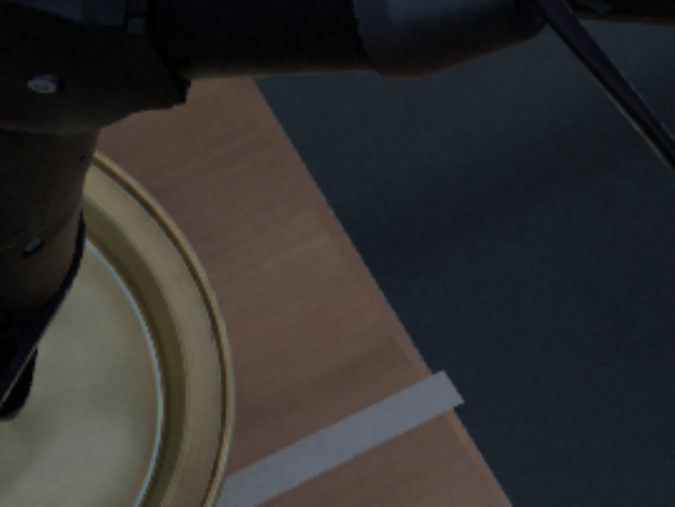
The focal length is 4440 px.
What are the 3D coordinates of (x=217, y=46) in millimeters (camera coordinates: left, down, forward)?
(24, -41, 890)

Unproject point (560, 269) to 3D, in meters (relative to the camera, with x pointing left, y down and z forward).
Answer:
(-0.106, 0.008, 2.111)

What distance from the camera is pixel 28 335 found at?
1.038 m

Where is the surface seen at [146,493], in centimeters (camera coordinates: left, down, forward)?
(4.9, 6.2, 114.2)

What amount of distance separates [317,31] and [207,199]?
0.410 m

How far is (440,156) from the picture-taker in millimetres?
1965

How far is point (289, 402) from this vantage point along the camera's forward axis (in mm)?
1265

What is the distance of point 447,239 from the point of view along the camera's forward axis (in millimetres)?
2070

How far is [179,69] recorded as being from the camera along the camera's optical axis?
900 millimetres

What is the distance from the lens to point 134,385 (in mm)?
1151

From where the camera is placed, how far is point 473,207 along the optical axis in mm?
2048

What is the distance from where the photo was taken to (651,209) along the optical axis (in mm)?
2129

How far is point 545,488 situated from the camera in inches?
81.26
